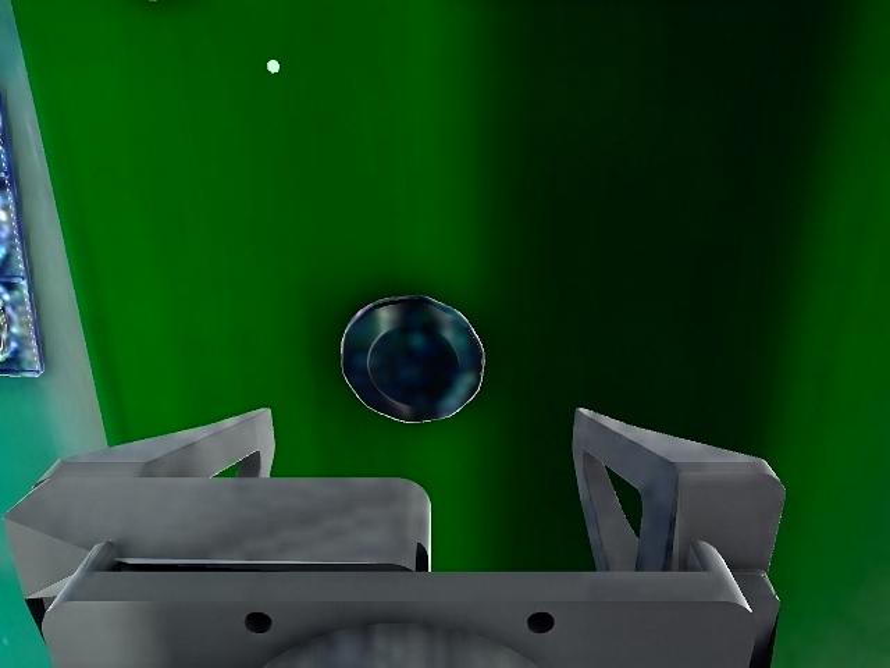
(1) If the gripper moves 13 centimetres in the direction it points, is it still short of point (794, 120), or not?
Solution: No
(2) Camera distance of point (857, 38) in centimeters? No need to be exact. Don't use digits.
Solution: Twenty-two centimetres
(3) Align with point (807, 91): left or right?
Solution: Right
